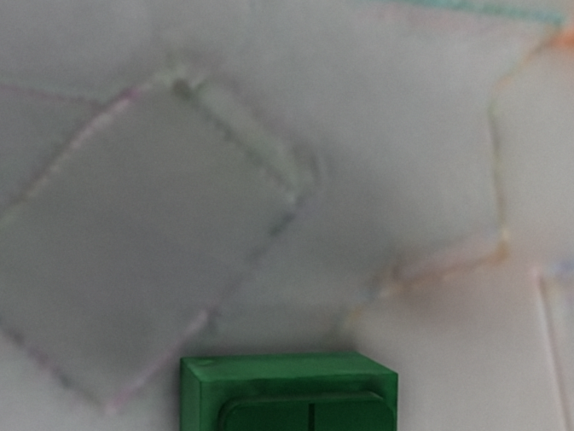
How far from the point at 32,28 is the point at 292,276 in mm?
59

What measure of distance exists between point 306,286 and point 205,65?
0.136ft

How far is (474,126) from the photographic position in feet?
0.558

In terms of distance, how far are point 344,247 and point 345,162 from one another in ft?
0.049

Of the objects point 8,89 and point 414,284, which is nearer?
point 8,89

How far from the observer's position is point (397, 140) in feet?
0.545

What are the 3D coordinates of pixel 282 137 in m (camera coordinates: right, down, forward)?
(-0.001, -0.013, 0.160)

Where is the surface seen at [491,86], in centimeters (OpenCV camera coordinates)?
(3.7, -2.3, 17.1)

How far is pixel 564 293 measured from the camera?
176 mm

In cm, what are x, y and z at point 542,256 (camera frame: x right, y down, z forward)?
(4.7, 0.8, 17.5)

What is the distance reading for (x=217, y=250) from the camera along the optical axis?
15.8cm

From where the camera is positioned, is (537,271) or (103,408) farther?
(537,271)

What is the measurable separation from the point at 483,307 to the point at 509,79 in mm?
41

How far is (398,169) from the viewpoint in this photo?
166 millimetres

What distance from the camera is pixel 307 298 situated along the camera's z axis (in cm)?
16.3

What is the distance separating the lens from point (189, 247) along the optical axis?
15.7 cm

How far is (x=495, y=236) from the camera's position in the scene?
0.172m

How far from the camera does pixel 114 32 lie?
5.98 inches

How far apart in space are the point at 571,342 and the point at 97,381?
88 mm

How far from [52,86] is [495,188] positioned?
8.0 centimetres

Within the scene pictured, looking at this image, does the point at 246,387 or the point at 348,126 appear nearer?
the point at 246,387
